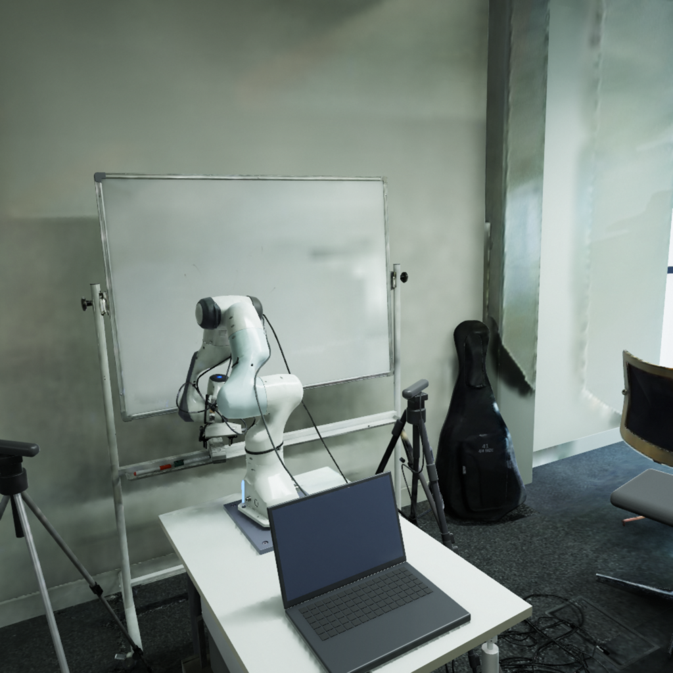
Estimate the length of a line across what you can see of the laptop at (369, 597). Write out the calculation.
Actual size ≈ 37.0 cm
Opposite edges: (317, 492), (398, 656)
Size in pixels = √((398 - 317)² + (656 - 492)²) = 183 px
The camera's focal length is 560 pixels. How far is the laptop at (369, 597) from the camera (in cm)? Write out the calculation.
Distance from the camera = focal length · actual size / size in pixels = 560 · 37.0 / 183 = 113.2 cm
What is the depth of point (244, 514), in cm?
165.7
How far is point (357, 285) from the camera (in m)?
2.460
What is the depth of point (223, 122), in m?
2.376
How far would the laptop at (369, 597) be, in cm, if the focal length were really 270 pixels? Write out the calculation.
Distance from the camera = focal length · actual size / size in pixels = 270 · 37.0 / 183 = 54.6 cm
